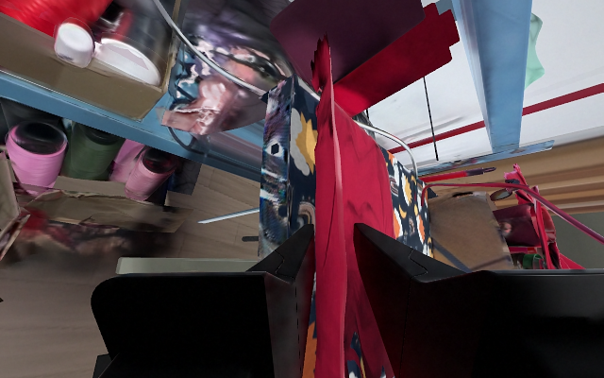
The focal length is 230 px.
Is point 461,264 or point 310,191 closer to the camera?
point 310,191

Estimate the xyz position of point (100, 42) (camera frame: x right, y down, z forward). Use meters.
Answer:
(-0.163, -0.118, 0.188)

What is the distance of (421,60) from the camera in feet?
0.958

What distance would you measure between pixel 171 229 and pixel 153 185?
0.838 feet

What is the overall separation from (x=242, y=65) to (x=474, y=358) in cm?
27.9

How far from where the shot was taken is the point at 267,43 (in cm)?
26.6

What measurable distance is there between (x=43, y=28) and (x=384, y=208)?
306mm

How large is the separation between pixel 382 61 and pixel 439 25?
0.068m

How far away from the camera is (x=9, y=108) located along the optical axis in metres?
0.332

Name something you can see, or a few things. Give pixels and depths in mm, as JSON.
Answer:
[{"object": "pink cone", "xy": [43, 151], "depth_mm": 376}, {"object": "box", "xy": [17, 41], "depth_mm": 162}]

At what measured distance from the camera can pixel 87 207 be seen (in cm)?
46.8

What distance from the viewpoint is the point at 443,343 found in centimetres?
4.5

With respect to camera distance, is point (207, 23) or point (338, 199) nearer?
point (338, 199)

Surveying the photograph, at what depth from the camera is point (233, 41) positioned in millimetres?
269

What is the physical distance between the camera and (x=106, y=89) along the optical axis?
0.209m

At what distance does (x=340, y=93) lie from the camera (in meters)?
0.346

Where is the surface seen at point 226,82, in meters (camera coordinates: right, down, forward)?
(-0.083, -0.116, 0.254)
